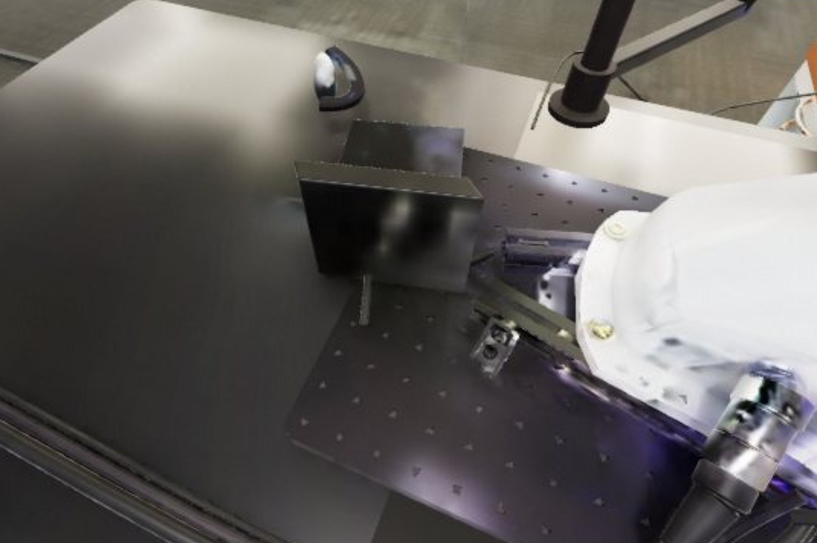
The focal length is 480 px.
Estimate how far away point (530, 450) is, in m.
0.29
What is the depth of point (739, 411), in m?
0.23
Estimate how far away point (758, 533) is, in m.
0.26
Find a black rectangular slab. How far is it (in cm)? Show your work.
Location: (425, 228)
Edge pixels: (299, 190), (480, 213)
Size in the image = √((480 − 299)² + (213 − 190)²) = 182 px
True size ≈ 11.3 cm
Depth = focal length × true size / size in the image = 480 × 11.3 / 182 = 29.8 cm
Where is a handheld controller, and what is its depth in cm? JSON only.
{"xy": [321, 69], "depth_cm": 50.5}
